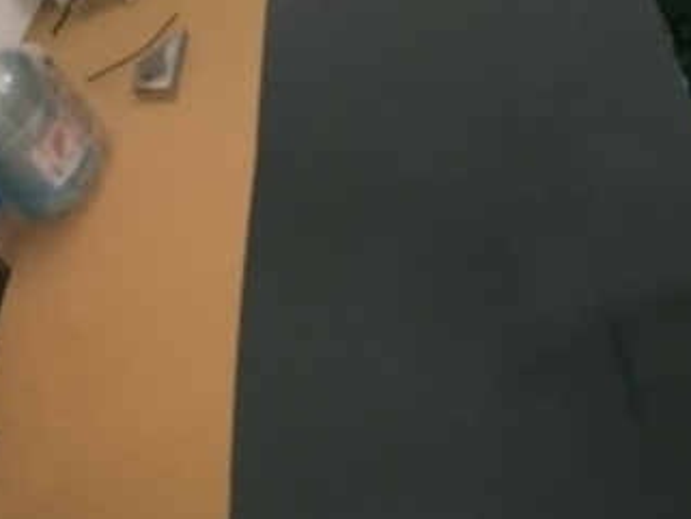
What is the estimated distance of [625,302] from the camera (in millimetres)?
330

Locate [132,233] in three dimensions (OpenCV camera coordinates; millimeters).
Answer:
(-467, -53, 1774)

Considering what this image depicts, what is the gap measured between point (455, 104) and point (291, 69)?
0.134m

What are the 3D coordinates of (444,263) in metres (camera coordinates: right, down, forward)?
(0.046, 0.002, 0.384)

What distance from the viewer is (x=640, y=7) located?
1.415 ft

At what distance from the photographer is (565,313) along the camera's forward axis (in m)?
0.340

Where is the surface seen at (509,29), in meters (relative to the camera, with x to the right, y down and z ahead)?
(0.093, -0.135, 0.465)

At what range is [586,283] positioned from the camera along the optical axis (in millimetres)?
344

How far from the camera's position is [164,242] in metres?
1.708

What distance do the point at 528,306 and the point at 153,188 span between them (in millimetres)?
1582

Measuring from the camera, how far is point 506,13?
475 mm

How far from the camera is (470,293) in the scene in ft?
1.206

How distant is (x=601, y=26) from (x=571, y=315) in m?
0.188

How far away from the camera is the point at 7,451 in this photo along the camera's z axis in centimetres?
156.6

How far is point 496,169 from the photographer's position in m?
0.405

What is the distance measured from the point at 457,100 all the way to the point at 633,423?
21.7 centimetres
